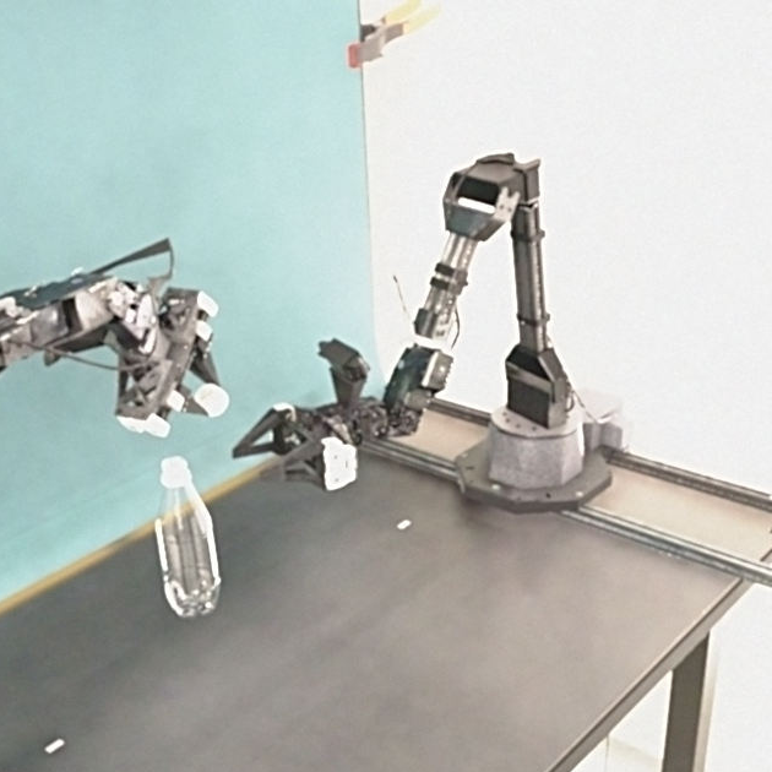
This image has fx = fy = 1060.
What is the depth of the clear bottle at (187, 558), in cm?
132.3
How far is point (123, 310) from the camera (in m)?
0.980
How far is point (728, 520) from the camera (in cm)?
140.9
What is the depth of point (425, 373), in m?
1.288
